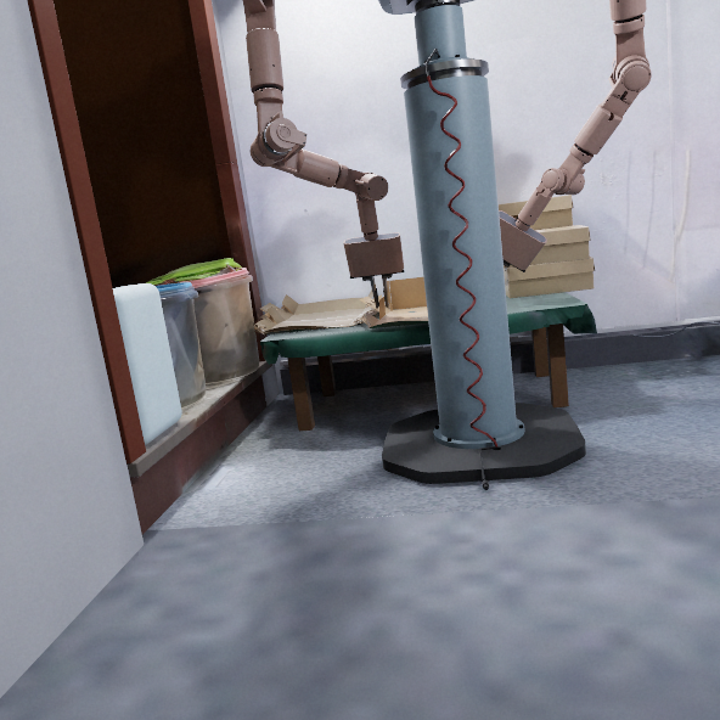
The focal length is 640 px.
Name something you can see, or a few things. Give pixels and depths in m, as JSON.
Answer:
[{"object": "green plastic bag", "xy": [175, 275], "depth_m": 1.770}]

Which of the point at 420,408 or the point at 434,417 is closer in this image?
the point at 434,417

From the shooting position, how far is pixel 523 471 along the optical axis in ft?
4.17

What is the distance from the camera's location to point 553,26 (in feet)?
6.22

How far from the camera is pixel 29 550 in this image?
0.90 metres

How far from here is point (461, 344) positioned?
1.37 meters

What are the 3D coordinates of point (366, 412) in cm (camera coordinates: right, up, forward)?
(2.0, -15.7, 188.7)

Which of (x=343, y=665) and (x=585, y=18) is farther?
(x=585, y=18)

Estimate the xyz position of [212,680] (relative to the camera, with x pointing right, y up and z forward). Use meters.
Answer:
(-0.187, -0.405, 0.801)

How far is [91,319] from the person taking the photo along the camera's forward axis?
110.9cm

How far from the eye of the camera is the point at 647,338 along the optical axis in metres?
2.03

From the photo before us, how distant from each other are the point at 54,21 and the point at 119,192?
1022mm

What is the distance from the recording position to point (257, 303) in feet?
6.57

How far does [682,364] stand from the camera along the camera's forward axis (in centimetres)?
196.0

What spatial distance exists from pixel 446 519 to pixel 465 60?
34.94 inches

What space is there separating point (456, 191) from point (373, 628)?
2.800 ft

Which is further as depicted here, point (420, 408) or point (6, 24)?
point (420, 408)

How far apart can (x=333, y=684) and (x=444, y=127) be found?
102.2cm
